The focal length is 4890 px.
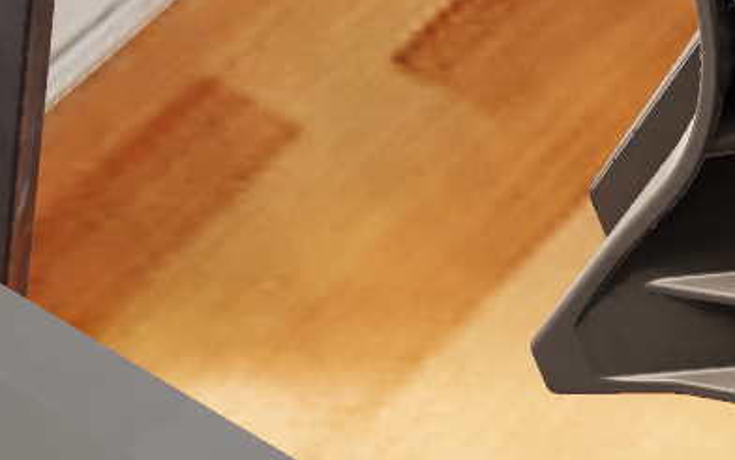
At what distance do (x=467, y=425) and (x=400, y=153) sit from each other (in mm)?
87

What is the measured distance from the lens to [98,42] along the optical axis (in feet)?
3.636

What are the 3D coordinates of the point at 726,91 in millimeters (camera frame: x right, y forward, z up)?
(62, 843, 24)

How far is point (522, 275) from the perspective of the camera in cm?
107.8

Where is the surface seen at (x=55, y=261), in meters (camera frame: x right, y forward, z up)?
(-0.068, 1.064, -0.007)

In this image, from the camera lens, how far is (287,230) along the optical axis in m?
1.081

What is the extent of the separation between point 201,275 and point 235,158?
0.131 feet

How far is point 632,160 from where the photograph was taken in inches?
36.79

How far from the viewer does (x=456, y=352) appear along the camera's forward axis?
1.058 meters

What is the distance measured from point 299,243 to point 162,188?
0.111 ft

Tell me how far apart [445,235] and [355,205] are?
0.070ft

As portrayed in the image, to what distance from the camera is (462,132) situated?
3.648 feet

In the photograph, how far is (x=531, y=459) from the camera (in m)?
1.036

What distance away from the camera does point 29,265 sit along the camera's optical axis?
101.4 centimetres

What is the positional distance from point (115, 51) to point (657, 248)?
10.48 inches

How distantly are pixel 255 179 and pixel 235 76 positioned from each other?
0.035m

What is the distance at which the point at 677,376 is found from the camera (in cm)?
89.7

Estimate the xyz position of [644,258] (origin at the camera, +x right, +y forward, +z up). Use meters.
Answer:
(0.050, 0.883, -0.005)
